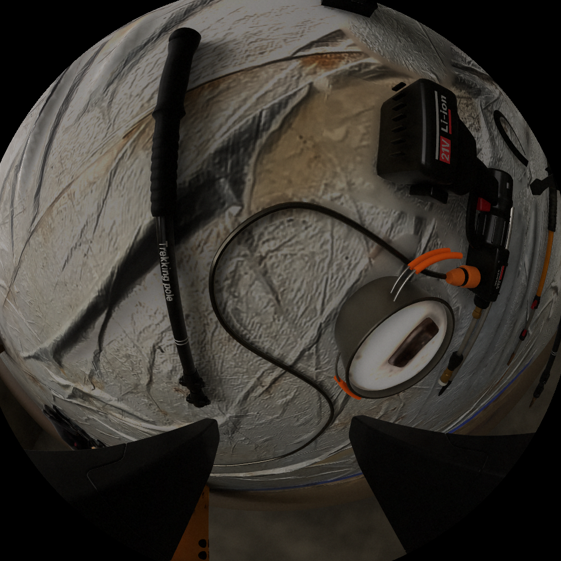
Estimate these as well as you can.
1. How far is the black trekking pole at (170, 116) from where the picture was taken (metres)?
0.114 m.
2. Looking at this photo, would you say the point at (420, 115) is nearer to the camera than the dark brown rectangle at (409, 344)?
Yep.
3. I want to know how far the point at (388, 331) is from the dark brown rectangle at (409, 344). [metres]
0.032 m.
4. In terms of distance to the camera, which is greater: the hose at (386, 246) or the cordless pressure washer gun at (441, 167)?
The hose.
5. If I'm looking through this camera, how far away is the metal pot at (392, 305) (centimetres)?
14.9 cm.
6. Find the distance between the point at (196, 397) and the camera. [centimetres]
23.4 cm.
